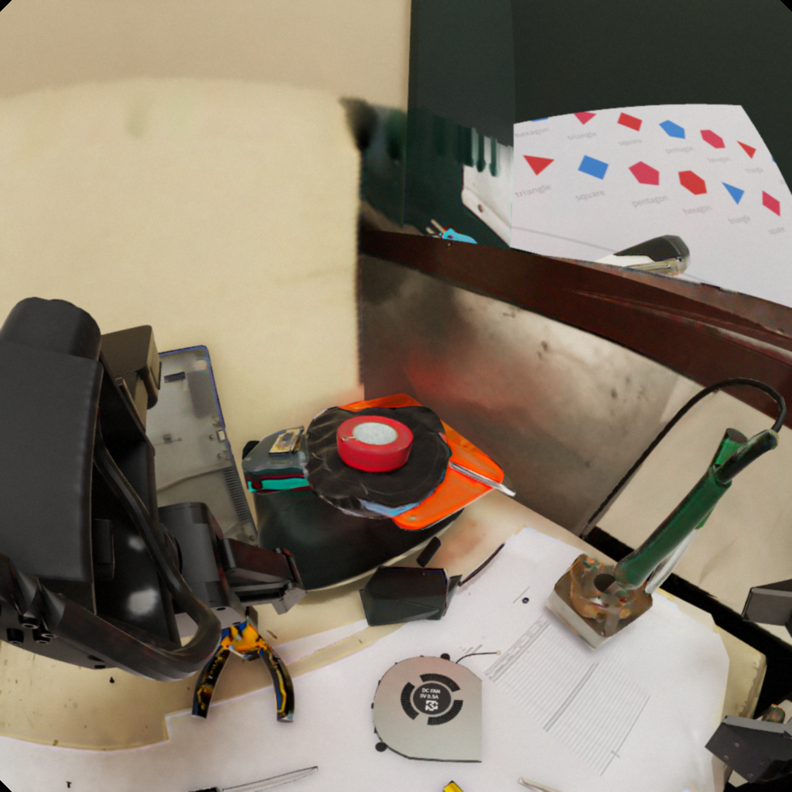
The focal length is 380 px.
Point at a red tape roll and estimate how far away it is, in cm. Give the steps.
Pixel: (385, 439)
Edge pixels: (337, 444), (412, 444)
Size in pixels = 412 - 337 = 75 px
Actual size ≈ 6.7 cm
Distance = focal length · actual size / size in pixels = 380 · 6.7 / 75 = 33.9 cm
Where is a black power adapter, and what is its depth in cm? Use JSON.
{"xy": [400, 585], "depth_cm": 30.5}
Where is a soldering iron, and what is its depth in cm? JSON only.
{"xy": [632, 578], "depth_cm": 21.6}
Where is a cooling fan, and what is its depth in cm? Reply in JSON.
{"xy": [434, 727], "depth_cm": 19.2}
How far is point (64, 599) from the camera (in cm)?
3.7
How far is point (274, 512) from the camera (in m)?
0.338
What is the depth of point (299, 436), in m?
0.358
